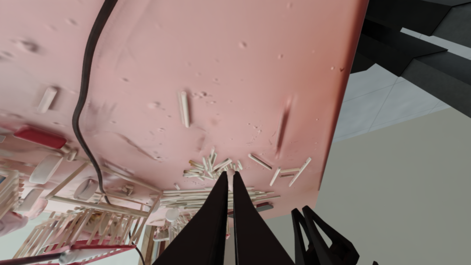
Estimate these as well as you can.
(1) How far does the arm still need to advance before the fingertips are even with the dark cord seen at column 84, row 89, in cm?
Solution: 4.5
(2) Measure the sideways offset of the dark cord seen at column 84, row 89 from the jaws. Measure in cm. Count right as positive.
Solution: -11.0
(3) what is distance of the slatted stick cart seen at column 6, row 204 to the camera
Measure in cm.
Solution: 16.5
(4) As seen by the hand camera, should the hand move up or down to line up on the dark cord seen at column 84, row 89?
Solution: up
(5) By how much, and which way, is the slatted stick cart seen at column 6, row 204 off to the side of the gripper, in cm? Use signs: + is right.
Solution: -25.4
